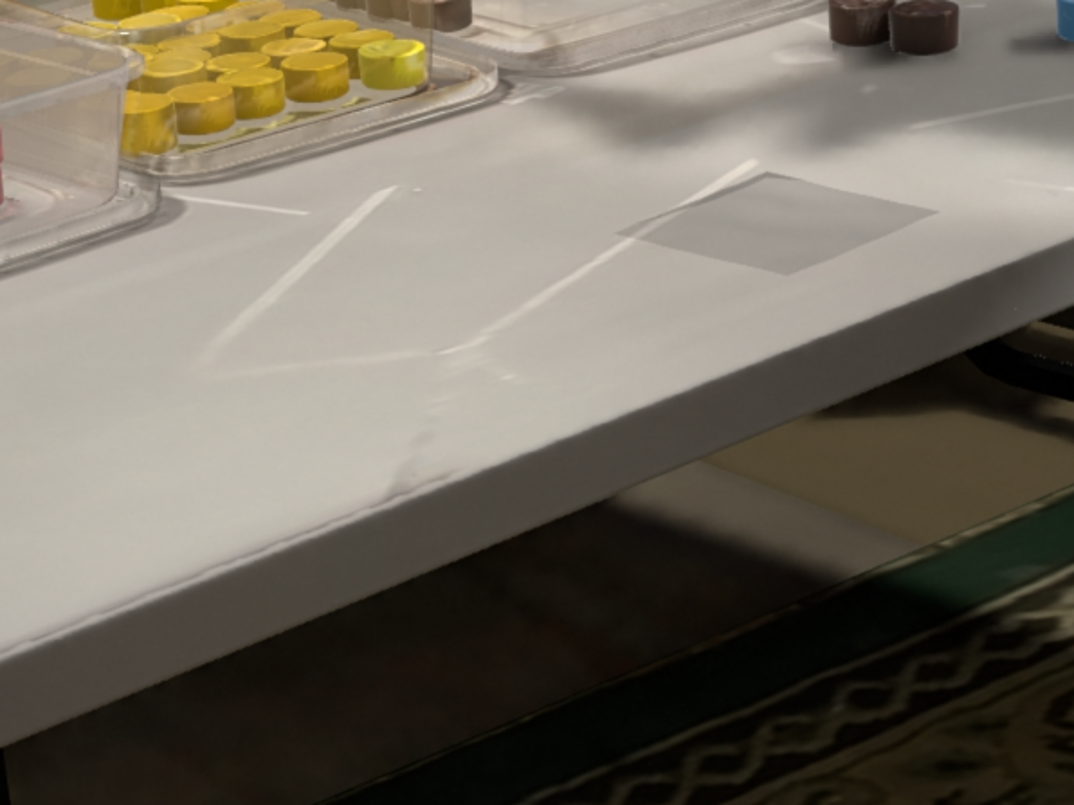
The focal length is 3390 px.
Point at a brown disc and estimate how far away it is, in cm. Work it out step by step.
Location: (916, 33)
Endpoints: (890, 27), (960, 27)
Size in pixels = 960 - 890 = 70 px
Actual size ≈ 2.0 cm
Distance = focal length × actual size / size in pixels = 3390 × 2.0 / 70 = 96.9 cm
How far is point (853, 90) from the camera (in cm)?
92.3
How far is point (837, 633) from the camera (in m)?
1.377
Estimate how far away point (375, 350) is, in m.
0.761
